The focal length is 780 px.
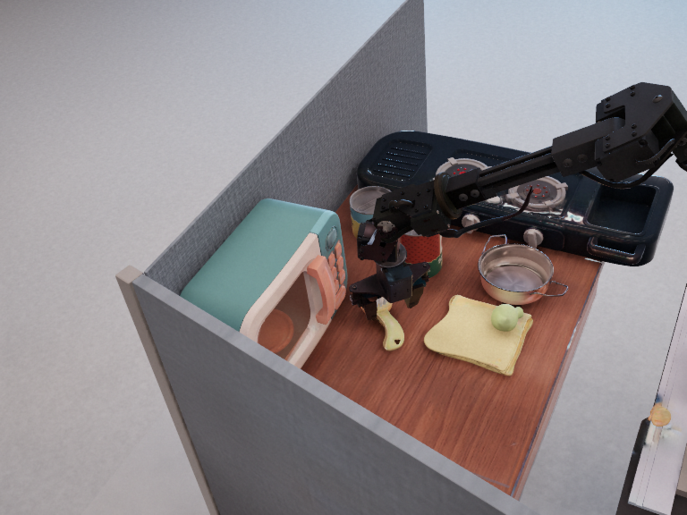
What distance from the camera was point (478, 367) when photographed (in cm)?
95.1

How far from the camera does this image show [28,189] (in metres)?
2.607

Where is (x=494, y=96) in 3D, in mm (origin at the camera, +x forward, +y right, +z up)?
(2766, 533, 571)

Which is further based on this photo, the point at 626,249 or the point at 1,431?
the point at 1,431

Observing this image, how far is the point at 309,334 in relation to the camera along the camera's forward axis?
979 millimetres

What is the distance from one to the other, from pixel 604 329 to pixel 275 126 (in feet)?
4.494

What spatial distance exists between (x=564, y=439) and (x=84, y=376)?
116.3 cm

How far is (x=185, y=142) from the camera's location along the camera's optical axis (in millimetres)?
2733

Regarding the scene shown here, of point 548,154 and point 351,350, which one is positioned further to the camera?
point 351,350

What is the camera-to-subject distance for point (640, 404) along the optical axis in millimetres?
1744

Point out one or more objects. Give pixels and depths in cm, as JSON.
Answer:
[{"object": "green toy vegetable", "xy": [500, 318], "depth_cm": 96.3}, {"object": "silver metal pot", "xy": [507, 276], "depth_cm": 106.1}, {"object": "pale yellow slab", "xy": [470, 321], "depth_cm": 99.6}]

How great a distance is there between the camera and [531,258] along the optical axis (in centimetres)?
106.2

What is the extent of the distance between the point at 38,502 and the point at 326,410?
126.3cm

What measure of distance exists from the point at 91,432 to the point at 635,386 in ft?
4.137

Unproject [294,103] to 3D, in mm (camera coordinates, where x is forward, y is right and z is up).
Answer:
(2861, -178, 564)

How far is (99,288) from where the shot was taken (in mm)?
2207

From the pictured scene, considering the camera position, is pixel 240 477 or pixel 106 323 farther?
pixel 106 323

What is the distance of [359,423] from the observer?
67.1 cm
